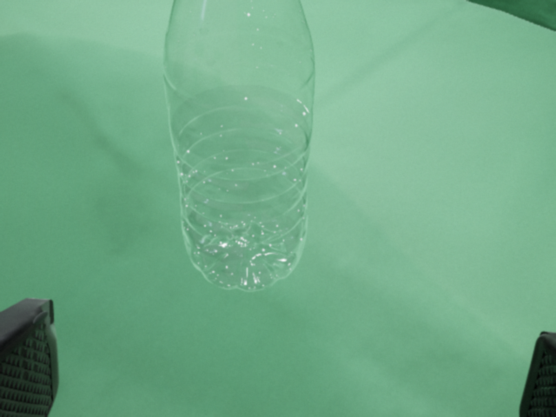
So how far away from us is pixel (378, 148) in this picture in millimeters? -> 387 mm
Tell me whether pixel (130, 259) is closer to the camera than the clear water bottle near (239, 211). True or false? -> False
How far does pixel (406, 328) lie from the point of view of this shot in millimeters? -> 287 mm
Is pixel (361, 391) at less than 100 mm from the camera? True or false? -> False
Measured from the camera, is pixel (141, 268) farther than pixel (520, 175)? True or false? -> False
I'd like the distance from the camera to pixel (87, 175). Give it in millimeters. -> 365 mm
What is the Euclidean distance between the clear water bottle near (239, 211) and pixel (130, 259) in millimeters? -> 85 mm
